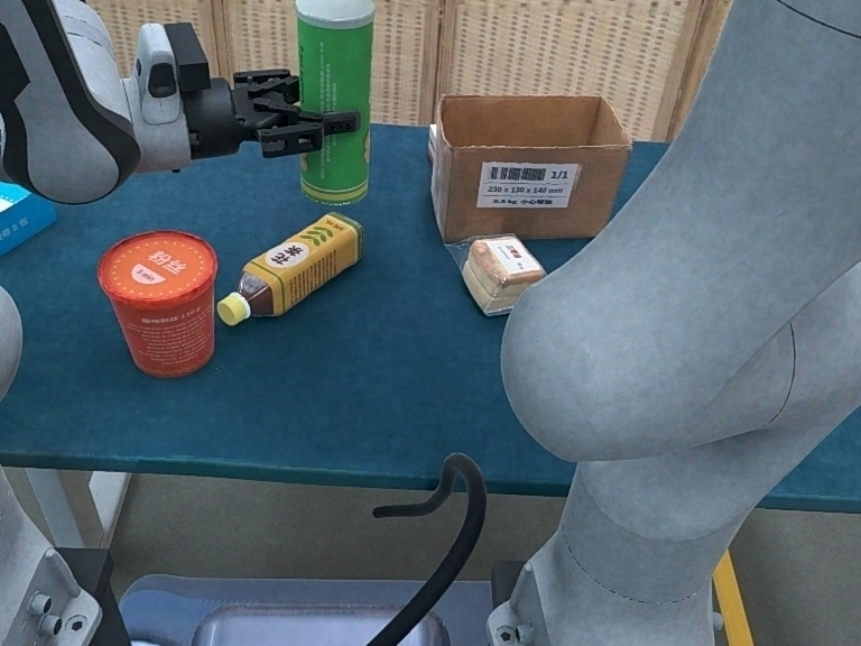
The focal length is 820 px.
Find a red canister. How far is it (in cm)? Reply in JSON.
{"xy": [173, 332], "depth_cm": 83.4}
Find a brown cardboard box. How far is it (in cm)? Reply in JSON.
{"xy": [546, 149], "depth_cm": 102.4}
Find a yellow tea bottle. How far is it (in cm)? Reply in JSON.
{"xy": [269, 289], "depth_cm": 92.6}
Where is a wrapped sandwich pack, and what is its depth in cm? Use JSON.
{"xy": [506, 257], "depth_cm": 98.6}
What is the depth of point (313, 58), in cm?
77.8
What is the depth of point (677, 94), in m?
1.77
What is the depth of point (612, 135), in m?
1.10
